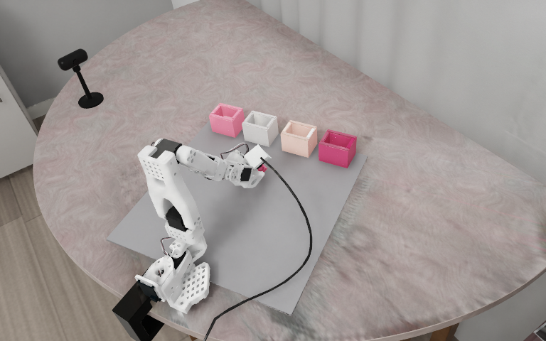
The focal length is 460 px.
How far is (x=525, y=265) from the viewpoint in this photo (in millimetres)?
744

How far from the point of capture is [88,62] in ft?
4.34

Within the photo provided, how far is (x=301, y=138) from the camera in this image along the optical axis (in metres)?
0.93

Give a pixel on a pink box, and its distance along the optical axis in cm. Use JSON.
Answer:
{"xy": [219, 118], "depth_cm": 100.4}

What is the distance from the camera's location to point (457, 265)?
29.72 inches

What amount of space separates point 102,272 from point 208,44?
0.77m

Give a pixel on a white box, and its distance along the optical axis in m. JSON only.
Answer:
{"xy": [266, 127], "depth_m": 0.962}

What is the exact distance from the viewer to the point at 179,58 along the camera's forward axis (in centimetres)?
129.2

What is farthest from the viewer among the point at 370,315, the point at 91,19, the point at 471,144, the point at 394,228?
the point at 91,19

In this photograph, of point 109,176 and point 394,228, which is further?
point 109,176

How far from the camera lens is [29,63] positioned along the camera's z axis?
2270 mm

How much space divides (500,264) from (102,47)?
226.9 cm

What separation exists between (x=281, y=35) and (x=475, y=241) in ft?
2.70

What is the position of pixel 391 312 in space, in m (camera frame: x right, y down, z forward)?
(0.184, 0.221, 0.707)

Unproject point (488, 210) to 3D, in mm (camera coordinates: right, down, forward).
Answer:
(392, 73, 828)

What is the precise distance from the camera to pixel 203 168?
26.12 inches

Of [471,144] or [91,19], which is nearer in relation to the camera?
[471,144]

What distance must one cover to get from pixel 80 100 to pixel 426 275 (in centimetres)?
93.3

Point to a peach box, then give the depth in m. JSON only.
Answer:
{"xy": [291, 138], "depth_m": 0.942}

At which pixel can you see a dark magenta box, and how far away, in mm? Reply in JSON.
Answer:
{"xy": [331, 146], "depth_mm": 906}

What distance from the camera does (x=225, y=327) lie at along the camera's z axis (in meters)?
0.71
